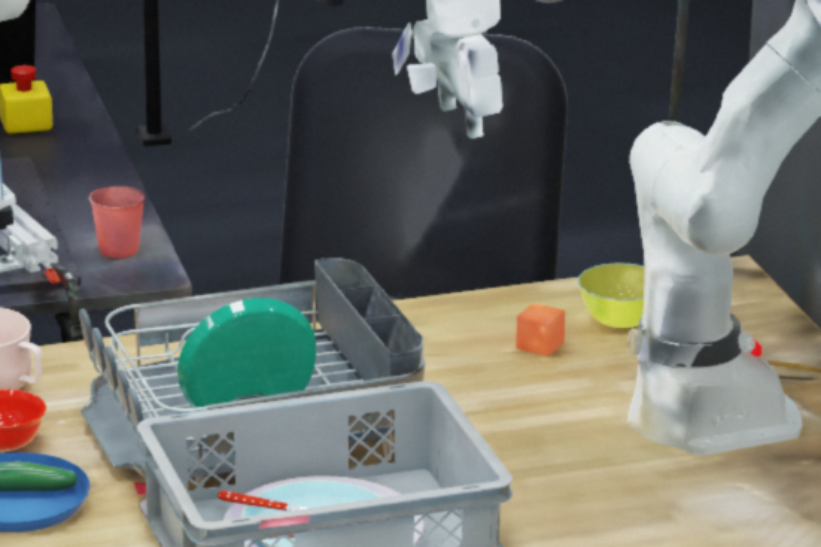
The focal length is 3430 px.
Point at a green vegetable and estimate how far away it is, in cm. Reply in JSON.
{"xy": [5, 473], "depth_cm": 428.6}
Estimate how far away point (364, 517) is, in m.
4.044
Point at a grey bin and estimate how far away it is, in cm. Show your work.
Position in the image: (286, 437)
Edge pixels: (146, 519), (507, 469)
Apparent size = sqrt((507 - 146)**2 + (519 - 469)**2) = 364 px
Real size ~ 46.1 cm
Depth = focal length * real size / apparent size = 3430 * 46.1 / 364 = 434.4 cm
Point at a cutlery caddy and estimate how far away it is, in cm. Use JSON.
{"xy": [368, 325], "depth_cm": 441.4}
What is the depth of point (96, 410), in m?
4.471
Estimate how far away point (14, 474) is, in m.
4.285
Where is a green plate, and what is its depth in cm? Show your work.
Position in the image: (246, 346)
Edge pixels: (179, 360), (315, 337)
Apparent size = sqrt((315 - 179)**2 + (360 - 337)**2) = 138 px
Real size ~ 17.7 cm
Depth = focal length * real size / apparent size = 3430 * 17.7 / 138 = 439.9 cm
